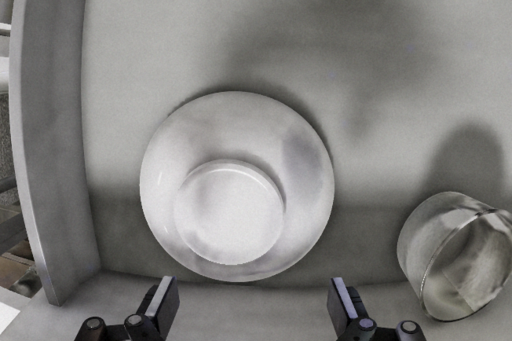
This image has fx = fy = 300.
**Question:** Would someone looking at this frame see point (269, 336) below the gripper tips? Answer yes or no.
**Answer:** Yes.

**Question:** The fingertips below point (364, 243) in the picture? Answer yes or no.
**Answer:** Yes.

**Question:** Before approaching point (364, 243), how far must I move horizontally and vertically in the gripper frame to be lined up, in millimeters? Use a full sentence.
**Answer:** Aligning the claw with point (364, 243) in the tool frame takes 97 mm to the right and 18 mm down.

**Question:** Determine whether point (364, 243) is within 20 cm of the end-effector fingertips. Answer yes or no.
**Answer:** yes

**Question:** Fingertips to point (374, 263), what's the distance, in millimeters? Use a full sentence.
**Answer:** The distance from the fingertips to point (374, 263) is 139 mm.

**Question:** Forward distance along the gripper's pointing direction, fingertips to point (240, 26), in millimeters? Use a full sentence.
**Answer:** Ignoring sideways offset, point (240, 26) is ahead of the fingertips along the approach axis by 76 mm.

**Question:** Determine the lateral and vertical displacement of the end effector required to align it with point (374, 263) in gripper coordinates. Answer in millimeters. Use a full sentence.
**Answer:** To line the gripper up with point (374, 263) in its own frame, it should move 110 mm to the right and 40 mm down.

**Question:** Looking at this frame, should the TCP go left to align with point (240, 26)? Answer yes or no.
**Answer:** yes

